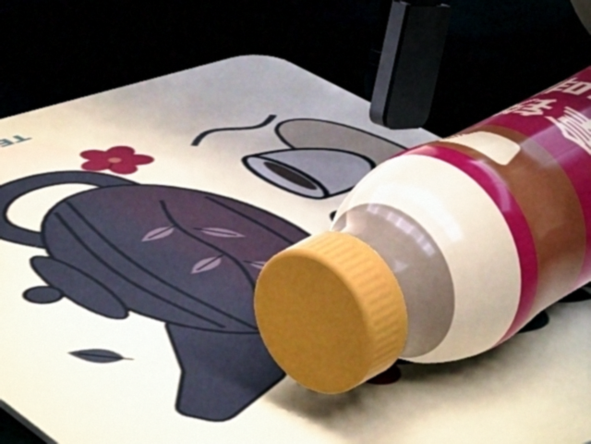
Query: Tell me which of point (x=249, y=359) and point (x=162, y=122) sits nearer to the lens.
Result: Point (x=249, y=359).
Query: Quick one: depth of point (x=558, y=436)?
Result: It's about 60.0 cm away.
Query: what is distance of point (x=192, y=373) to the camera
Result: 62.4 cm from the camera.
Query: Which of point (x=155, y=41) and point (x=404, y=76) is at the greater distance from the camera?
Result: I think point (x=155, y=41).
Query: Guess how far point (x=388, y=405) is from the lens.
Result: I'd estimate 61.1 cm.
